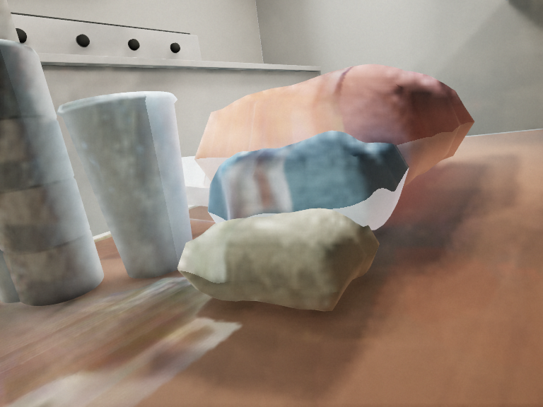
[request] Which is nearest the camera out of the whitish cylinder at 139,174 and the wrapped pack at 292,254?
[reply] the wrapped pack
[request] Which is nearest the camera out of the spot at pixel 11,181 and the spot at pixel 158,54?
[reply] the spot at pixel 11,181
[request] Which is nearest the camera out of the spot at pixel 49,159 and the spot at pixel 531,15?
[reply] the spot at pixel 49,159
